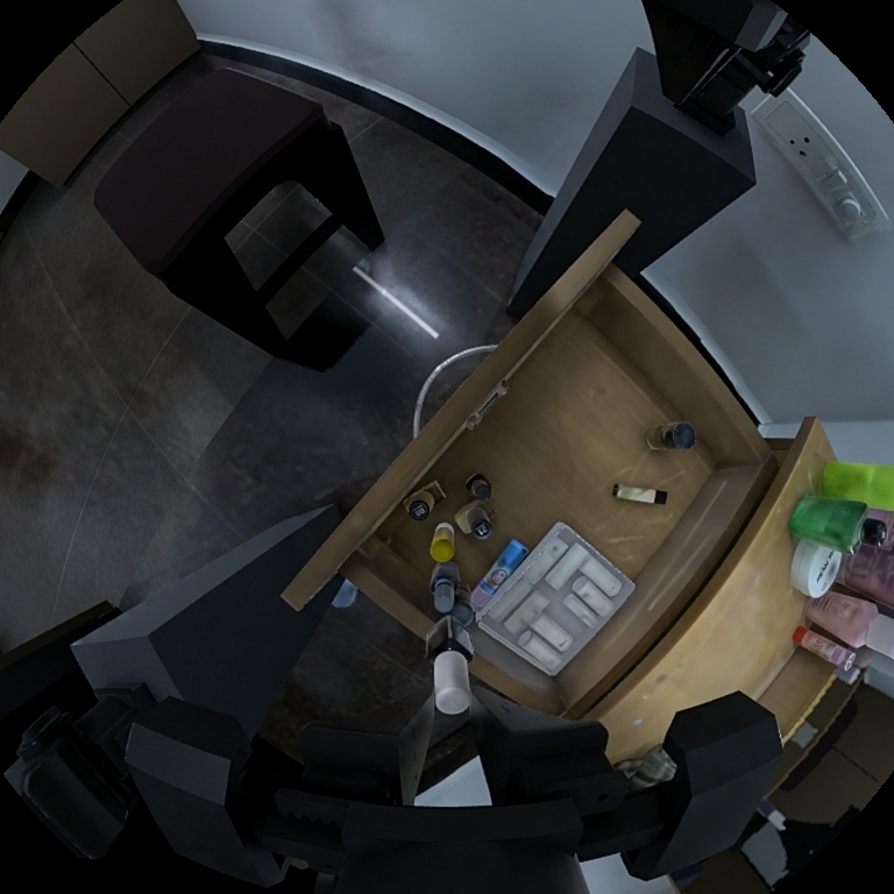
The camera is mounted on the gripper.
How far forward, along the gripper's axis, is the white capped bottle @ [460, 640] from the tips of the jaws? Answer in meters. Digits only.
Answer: 0.035
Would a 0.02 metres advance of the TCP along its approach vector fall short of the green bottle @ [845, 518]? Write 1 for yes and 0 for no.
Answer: 0
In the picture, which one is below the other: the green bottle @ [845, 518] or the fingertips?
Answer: the fingertips
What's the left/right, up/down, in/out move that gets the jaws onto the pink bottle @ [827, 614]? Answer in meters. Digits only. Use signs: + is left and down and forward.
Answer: (-0.333, 0.033, 0.046)
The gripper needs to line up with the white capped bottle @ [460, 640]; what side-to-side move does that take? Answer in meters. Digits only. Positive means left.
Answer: -0.004
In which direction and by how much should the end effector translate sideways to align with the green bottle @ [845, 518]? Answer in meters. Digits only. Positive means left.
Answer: -0.279
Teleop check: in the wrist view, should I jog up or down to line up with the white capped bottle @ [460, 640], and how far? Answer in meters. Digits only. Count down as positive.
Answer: -0.011
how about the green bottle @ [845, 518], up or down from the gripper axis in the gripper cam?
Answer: up
